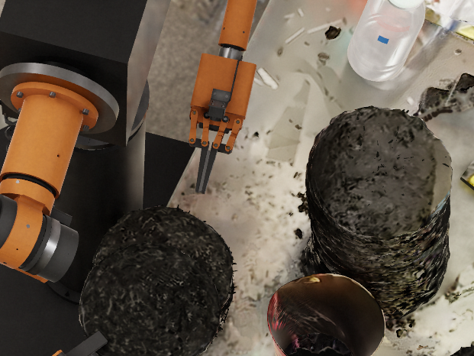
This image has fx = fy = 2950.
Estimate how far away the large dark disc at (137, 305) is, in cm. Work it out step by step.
Actual span ≈ 20.9 cm
Opposite edges: (82, 291), (218, 327)
Span in pixels = √((218 - 82)² + (327 - 291)²) = 141 px
Distance = focal length × actual span / span in pixels = 2950 × 20.9 / 141 = 437.3 cm
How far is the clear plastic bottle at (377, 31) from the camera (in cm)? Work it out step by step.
Actual span ≈ 9.1 cm
Opposite edges: (358, 23), (412, 47)
Span in pixels = √((412 - 358)² + (47 - 23)²) = 59 px
Distance = focal length × actual span / span in pixels = 2950 × 9.1 / 59 = 455.0 cm
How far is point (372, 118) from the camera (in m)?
4.278
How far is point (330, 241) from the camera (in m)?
4.315
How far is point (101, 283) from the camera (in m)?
4.396
